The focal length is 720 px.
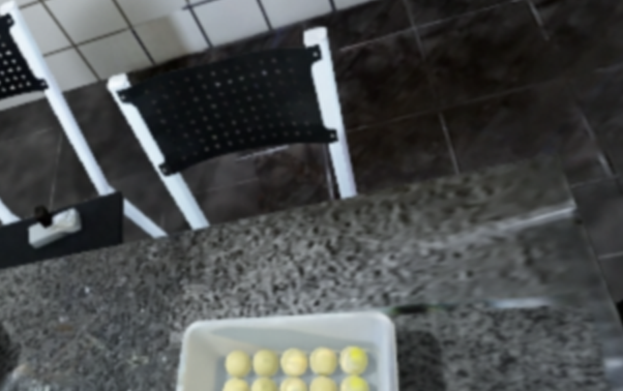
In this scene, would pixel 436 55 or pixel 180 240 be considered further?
pixel 436 55

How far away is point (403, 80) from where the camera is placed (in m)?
2.077

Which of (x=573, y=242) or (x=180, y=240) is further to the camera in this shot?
(x=180, y=240)

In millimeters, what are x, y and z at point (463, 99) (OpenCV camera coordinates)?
(395, -258, 1989)

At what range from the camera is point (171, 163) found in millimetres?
1206

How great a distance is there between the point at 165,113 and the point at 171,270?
10.22 inches

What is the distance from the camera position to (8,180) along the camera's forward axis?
2.281 meters

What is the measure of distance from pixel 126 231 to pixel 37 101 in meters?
0.758

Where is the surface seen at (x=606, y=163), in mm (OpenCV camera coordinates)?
(667, -80, 1791)

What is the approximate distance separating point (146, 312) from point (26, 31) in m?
0.656

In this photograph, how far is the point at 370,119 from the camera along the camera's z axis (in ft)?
6.671

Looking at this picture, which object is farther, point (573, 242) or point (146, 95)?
point (146, 95)

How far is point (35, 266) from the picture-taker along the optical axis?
3.763 feet

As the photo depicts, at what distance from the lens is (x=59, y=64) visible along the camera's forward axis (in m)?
2.343

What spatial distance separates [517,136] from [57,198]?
4.408 feet

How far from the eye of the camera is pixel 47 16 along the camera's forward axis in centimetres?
216.3

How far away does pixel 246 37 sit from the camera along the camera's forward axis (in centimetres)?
234.6
